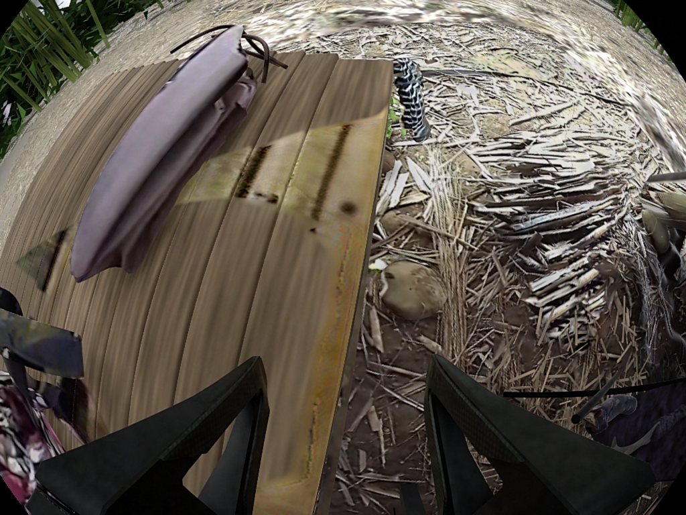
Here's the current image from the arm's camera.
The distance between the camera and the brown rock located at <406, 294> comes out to 27 inches.
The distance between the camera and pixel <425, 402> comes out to 3 inches.
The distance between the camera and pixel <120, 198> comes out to 6 inches.
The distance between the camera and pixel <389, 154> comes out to 34 inches.
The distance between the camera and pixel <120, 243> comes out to 6 inches.
